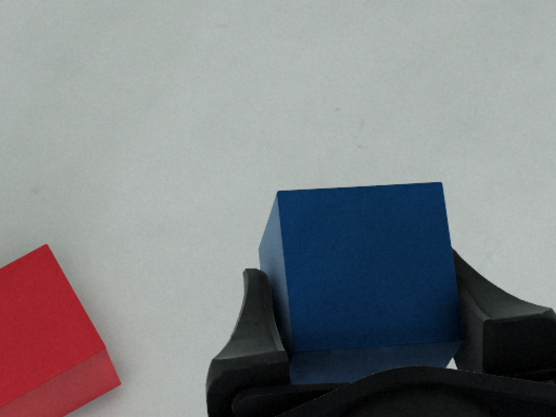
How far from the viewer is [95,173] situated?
0.892 metres

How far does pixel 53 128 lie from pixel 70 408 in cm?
12.6

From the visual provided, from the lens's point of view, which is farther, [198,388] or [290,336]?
[198,388]

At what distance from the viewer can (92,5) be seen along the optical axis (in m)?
0.921

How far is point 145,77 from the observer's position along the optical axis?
90.7 centimetres

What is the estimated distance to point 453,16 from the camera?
35.85 inches

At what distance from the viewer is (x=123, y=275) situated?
0.875 m

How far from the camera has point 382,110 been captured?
2.940 feet

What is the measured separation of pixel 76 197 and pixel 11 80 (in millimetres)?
63

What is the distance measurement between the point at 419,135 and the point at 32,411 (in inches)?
7.92

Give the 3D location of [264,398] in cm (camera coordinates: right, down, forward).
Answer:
(-0.4, 5.1, 57.0)

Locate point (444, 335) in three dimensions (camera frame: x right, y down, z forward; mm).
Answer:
(48, 37, 606)

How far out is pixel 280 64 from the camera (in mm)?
906

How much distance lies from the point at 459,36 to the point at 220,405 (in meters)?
0.366

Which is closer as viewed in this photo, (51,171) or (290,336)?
(290,336)

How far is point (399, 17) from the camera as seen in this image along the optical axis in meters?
0.912

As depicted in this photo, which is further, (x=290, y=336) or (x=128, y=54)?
(x=128, y=54)
